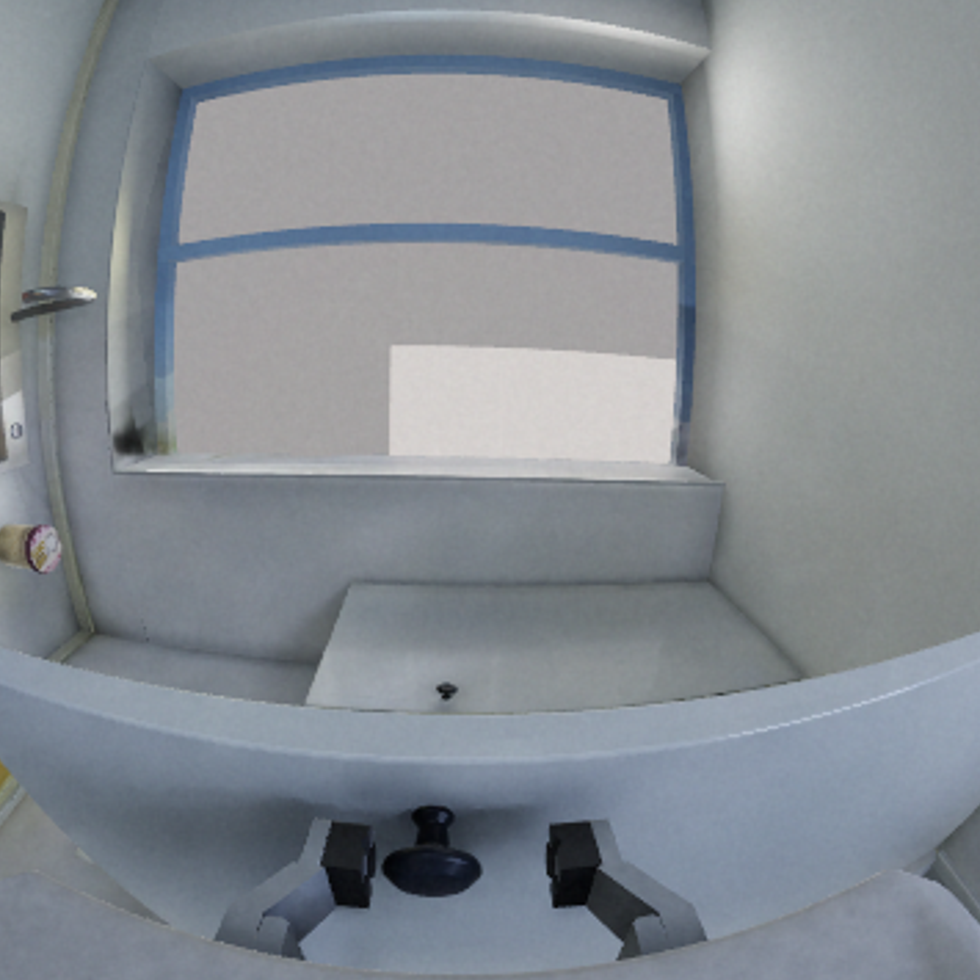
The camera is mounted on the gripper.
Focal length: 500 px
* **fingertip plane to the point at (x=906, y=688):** 0.008 metres
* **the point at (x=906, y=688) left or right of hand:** right
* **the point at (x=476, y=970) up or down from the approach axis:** down
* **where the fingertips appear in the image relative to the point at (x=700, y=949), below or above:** above
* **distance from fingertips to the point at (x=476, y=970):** 0.256 metres
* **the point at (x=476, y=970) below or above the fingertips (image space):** below
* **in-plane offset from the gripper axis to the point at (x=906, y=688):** 0.151 metres to the right / 0.021 metres up
